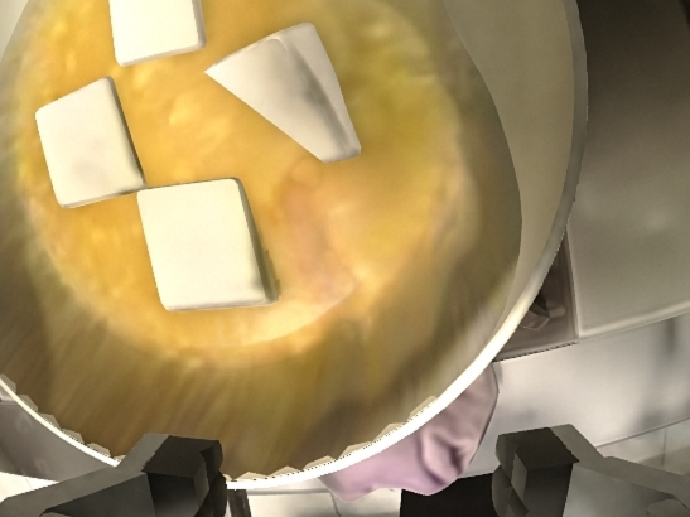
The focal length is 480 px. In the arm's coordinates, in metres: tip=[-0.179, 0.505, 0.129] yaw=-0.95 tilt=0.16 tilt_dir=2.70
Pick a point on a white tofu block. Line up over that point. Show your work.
White tofu block: at (82, 158)
Going straight down, the gripper lands at: (389, 325)
Error right in the image ≈ -0.136 m
Error up in the image ≈ 0.066 m
Image right, in the arm's axes = (cos(yaw), sin(yaw)) = (cos(-0.95), sin(-0.95)) = (0.582, -0.813)
Image up, in the arm's axes = (-sin(yaw), cos(yaw)) = (0.813, 0.582)
Move = error right × image right + error up × image up = -0.136 × (0.582, -0.813) + 0.066 × (0.813, 0.582) = (-0.025, 0.149) m
Target = tip + move = (-0.179, 0.505) + (-0.025, 0.149) = (-0.204, 0.654) m
Distance to move = √((-0.025)² + 0.149²) = 0.151 m
Lined up before the move (within 0.02 m)? 0.151 ≥ 0.02, so no
